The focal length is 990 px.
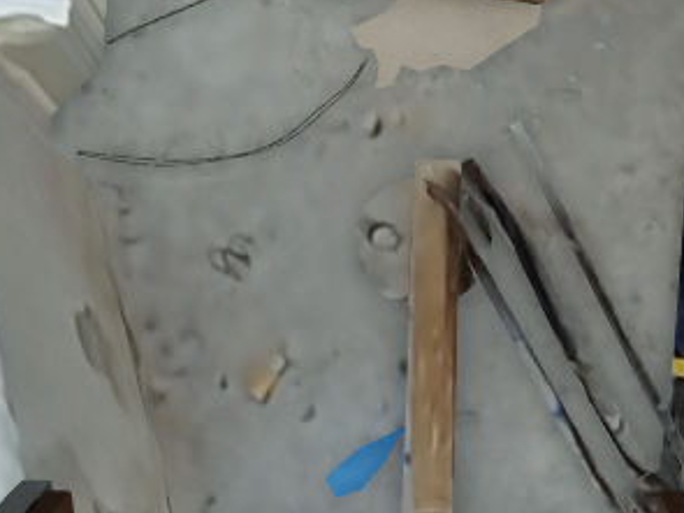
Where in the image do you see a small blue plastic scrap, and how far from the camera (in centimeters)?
(346, 477), 53.7 centimeters

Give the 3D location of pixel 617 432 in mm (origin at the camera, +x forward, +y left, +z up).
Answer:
(515, -147, -94)

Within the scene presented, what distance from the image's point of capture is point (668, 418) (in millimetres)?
509

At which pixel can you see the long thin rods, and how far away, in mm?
[629,344], 520 mm

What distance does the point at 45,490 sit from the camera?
13.0 centimetres

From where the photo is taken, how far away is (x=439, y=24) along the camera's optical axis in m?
0.618

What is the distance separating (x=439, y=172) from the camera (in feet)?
1.843

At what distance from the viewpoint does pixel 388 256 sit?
572 mm

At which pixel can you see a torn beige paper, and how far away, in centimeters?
(471, 33), 61.4 centimeters

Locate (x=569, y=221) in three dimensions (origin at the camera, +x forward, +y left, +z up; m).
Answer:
(0.545, -0.128, 0.020)

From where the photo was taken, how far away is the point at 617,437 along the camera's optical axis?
51.5cm

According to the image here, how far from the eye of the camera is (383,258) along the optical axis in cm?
57.2

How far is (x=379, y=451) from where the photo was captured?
539 millimetres
